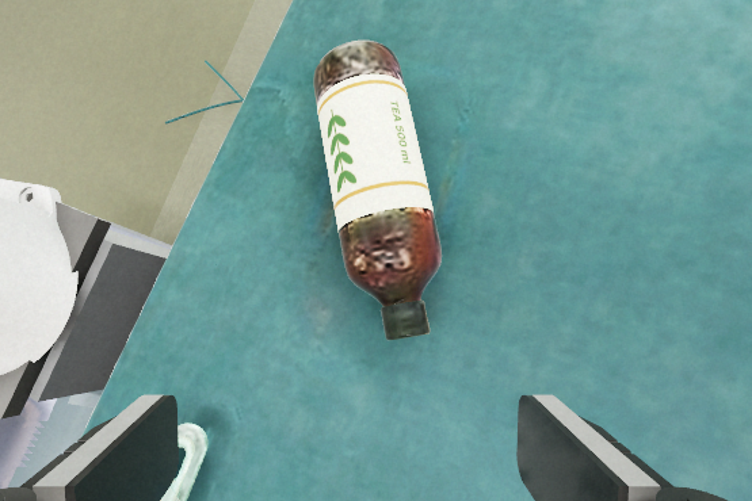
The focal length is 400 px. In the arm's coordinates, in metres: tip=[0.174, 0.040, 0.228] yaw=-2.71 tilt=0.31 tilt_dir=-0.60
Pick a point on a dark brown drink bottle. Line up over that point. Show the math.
Dark brown drink bottle: at (367, 202)
Going straight down, the gripper lands at: (391, 363)
Offset right in the image ≈ -0.008 m
Offset up in the image ≈ 0.100 m
Image right, in the arm's axes = (cos(yaw), sin(yaw)) = (cos(-2.71), sin(-2.71)) = (-0.908, -0.418)
Image up, in the arm's axes = (-sin(yaw), cos(yaw)) = (0.418, -0.908)
Move = offset right × image right + offset up × image up = -0.008 × (-0.908, -0.418) + 0.100 × (0.418, -0.908) = (0.049, -0.087) m
Target = tip + move = (0.174, 0.040) + (0.049, -0.087) = (0.223, -0.047) m
Distance to move = √(0.049² + (-0.087)²) = 0.100 m
Already lined up (within 0.02 m)? 0.100 ≥ 0.02, so no
